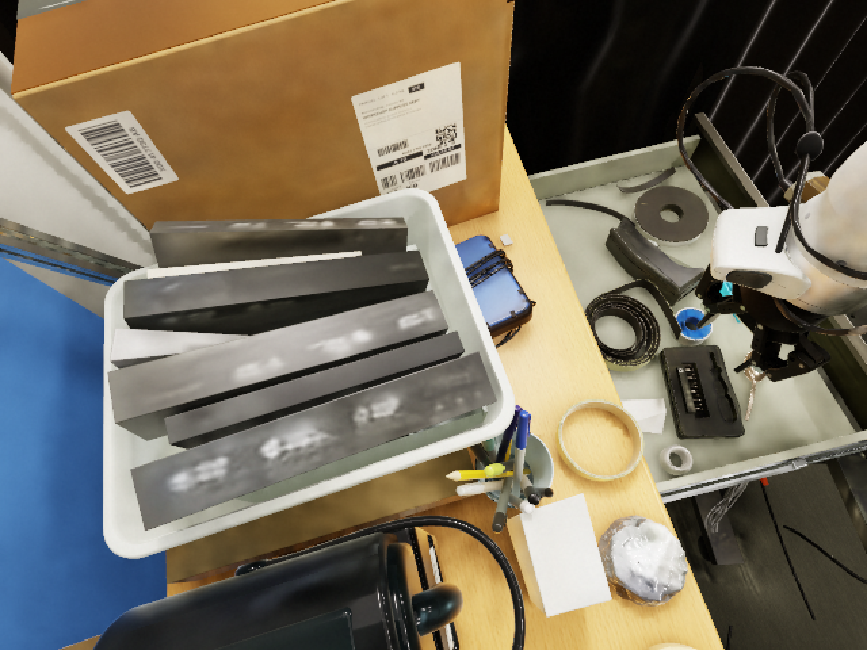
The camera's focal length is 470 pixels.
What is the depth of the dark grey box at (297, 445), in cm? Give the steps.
Real size ≈ 26.6 cm
Edge pixels: (137, 500), (489, 380)
Size in the image = √((489 − 137)² + (500 − 380)²) = 372 px
Distance = focal length × real size ÷ size in the image = 470 × 26.6 ÷ 372 = 33.6 cm
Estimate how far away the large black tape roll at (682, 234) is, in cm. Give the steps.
Real size ≈ 11.6 cm
Edge pixels: (636, 199), (702, 232)
Size in the image = √((702 − 636)² + (232 − 199)²) = 74 px
Distance = focal length × real size ÷ size in the image = 470 × 11.6 ÷ 74 = 73.7 cm
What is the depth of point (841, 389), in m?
0.653
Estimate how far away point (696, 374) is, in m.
0.661
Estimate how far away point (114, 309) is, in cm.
45.0
